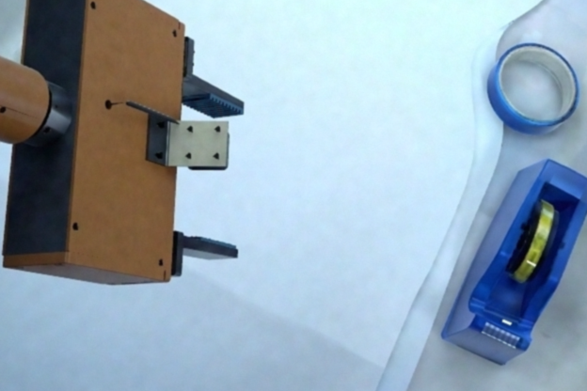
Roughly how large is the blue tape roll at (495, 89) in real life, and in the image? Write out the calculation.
Real span ≈ 9.3 cm
Opposite edges: (500, 57), (564, 121)
Span in pixels = √((564 − 500)² + (121 − 57)²) = 91 px
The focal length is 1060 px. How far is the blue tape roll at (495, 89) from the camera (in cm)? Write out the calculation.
Depth = focal length × real span ÷ span in pixels = 1060 × 9.3 ÷ 91 = 108.3 cm
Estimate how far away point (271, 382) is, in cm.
100.5
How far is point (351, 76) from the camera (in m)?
1.092
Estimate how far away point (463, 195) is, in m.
1.082
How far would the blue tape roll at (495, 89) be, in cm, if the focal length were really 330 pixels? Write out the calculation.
Depth = focal length × real span ÷ span in pixels = 330 × 9.3 ÷ 91 = 33.7 cm
